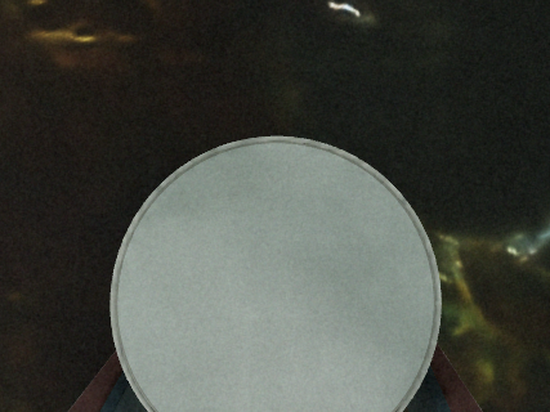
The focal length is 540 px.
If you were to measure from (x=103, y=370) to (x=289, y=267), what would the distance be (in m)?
0.055

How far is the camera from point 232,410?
12.0 cm

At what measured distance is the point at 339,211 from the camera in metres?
0.125

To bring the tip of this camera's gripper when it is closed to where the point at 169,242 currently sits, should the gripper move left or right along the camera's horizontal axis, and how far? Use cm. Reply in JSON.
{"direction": "left", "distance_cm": 2.6}

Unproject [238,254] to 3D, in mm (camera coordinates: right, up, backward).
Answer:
(-8, -11, -125)

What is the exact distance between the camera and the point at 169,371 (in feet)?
0.400

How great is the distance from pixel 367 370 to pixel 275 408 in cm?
2.2

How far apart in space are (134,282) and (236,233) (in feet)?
0.085

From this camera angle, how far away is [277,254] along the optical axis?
0.124 m

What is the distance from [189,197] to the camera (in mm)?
127

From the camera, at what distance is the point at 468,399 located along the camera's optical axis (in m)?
0.122

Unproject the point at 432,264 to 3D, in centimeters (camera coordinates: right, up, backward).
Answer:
(3.6, -1.4, -12.3)

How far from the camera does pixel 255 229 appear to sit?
12.5 cm

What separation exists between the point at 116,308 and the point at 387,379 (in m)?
0.063

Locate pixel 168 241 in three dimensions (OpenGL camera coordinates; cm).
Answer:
(-2.5, -0.8, -12.6)

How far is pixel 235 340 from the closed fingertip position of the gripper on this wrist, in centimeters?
4.7

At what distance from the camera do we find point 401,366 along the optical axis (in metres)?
0.120

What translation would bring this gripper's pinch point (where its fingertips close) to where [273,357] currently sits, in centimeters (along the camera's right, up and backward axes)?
(-0.2, 1.0, 4.5)

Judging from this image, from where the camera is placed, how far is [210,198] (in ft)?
0.416

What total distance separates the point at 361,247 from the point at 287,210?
0.063ft
